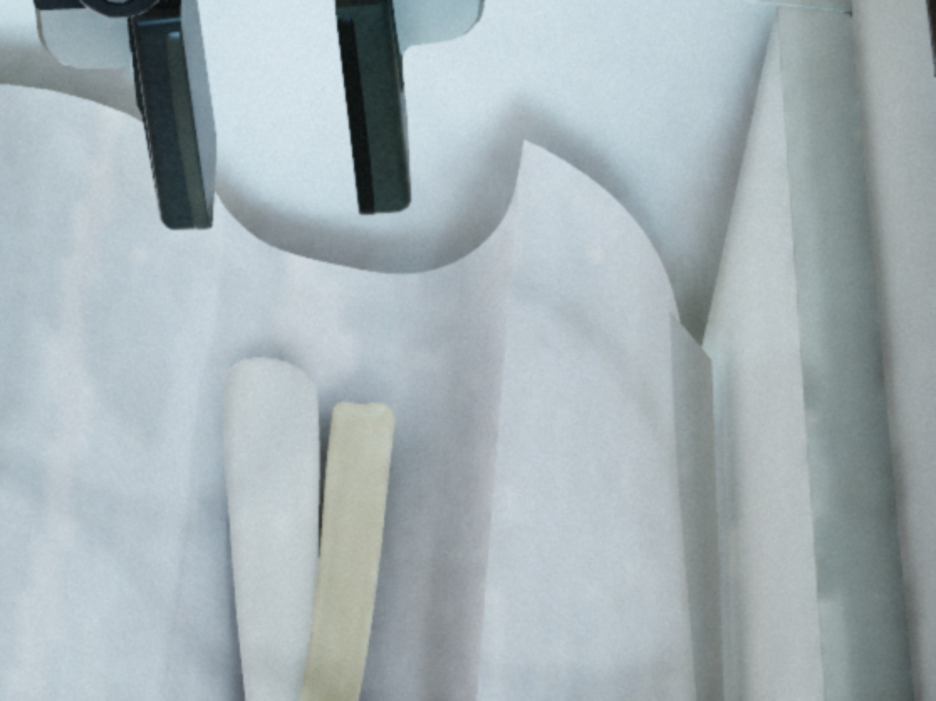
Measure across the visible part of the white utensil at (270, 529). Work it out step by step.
Actual size ≈ 1.5 cm
Opposite edges: (230, 529), (318, 529)
Size in pixels = 318 - 230 = 88 px
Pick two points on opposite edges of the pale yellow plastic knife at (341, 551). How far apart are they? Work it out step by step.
Actual size ≈ 1.0 cm
Opposite edges: (320, 549), (380, 556)
Size in pixels = √((380 - 320)² + (556 - 549)²) = 60 px
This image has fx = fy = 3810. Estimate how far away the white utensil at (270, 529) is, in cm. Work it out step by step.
Distance from the camera = focal length × actual size / size in pixels = 3810 × 1.5 / 88 = 64.9 cm
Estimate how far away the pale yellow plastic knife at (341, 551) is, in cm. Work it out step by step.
Distance from the camera = focal length × actual size / size in pixels = 3810 × 1.0 / 60 = 63.5 cm
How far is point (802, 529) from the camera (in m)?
0.595
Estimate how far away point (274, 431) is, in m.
0.658
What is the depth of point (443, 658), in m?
0.624
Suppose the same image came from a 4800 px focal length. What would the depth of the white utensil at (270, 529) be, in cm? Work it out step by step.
Distance from the camera = focal length × actual size / size in pixels = 4800 × 1.5 / 88 = 81.8 cm
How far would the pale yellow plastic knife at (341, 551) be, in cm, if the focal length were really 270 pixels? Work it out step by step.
Distance from the camera = focal length × actual size / size in pixels = 270 × 1.0 / 60 = 4.5 cm
